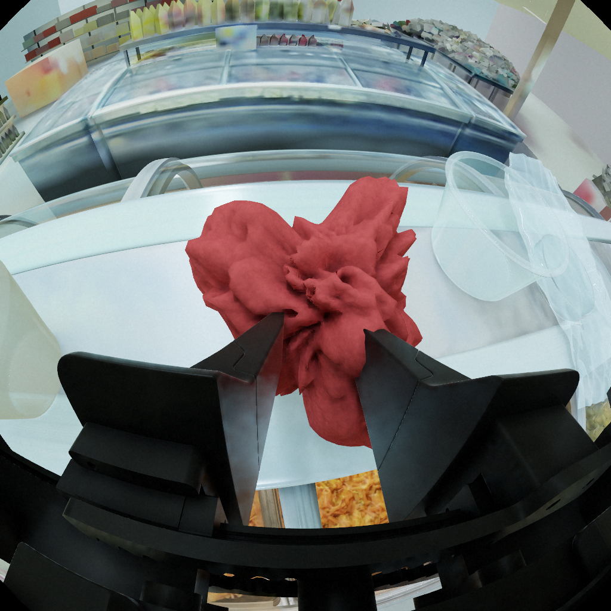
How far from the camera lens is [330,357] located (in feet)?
0.318

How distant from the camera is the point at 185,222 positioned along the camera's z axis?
0.240 m

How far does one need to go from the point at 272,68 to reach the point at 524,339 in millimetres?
1898

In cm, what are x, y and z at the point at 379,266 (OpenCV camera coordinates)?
(3.1, -1.6, 11.6)

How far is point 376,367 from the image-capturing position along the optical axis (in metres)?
0.080

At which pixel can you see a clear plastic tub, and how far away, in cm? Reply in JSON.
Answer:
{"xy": [492, 252], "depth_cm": 17.5}

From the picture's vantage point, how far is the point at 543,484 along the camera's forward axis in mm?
24

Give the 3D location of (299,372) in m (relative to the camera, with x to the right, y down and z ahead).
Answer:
(-0.002, 0.026, 0.110)

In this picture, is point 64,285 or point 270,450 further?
point 64,285

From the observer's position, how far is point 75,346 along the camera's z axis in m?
0.178

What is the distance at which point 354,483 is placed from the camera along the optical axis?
55.7 centimetres

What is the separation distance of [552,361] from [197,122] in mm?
1847

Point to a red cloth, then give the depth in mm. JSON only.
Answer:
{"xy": [289, 274], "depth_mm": 102}

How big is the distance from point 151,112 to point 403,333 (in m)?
1.821

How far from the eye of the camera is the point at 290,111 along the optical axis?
1.406 meters

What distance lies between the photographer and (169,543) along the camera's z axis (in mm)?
21

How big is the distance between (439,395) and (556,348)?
11.77 inches

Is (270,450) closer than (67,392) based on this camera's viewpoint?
No

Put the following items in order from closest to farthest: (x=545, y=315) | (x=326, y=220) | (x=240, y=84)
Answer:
(x=326, y=220) → (x=545, y=315) → (x=240, y=84)
